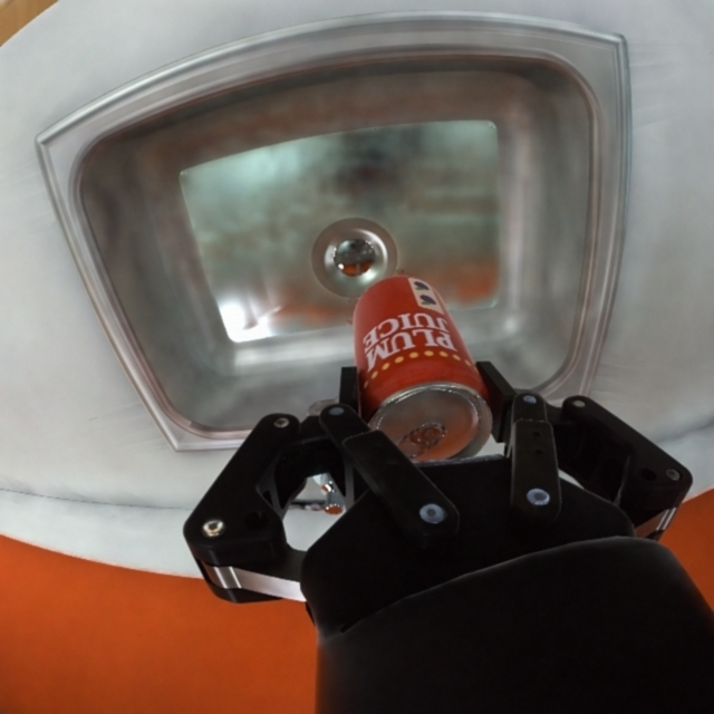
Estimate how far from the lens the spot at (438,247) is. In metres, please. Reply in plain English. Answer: Estimated at 0.375m.
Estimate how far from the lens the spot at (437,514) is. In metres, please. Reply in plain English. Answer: Estimated at 0.072m.
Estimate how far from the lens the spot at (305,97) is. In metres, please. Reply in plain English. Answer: Estimated at 0.269m.
